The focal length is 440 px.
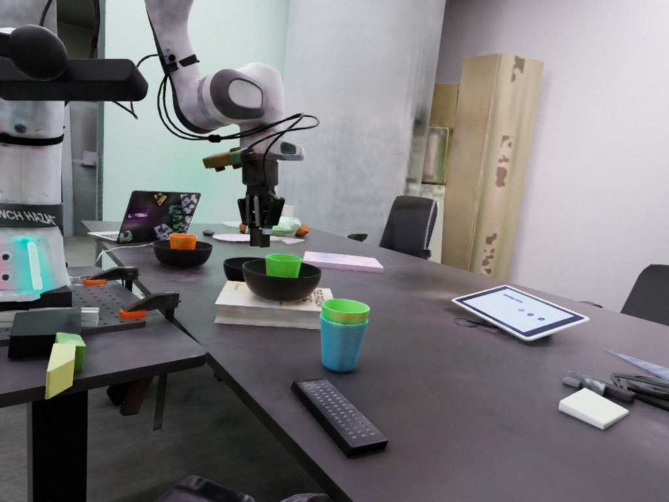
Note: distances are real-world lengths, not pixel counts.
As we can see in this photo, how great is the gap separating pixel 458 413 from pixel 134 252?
1190 millimetres

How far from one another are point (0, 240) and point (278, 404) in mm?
479

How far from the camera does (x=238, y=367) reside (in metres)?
0.687

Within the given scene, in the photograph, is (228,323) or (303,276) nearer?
(228,323)

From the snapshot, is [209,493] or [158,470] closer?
[209,493]

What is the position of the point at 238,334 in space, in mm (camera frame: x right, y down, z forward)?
(-179, 157, 822)

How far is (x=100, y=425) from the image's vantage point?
171.4 cm

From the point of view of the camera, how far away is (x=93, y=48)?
0.792 m

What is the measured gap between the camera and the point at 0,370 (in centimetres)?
55.4

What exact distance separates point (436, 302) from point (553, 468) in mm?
710

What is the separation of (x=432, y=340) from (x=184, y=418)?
4.374 ft

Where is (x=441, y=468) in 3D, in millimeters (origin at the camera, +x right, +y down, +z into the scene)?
(119, 242, 491)

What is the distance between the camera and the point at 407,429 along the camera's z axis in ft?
1.849

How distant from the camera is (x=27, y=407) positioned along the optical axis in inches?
32.18

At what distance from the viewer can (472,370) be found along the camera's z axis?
2.527 feet

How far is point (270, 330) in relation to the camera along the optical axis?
0.863 meters

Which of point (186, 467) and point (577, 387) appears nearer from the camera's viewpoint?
point (577, 387)
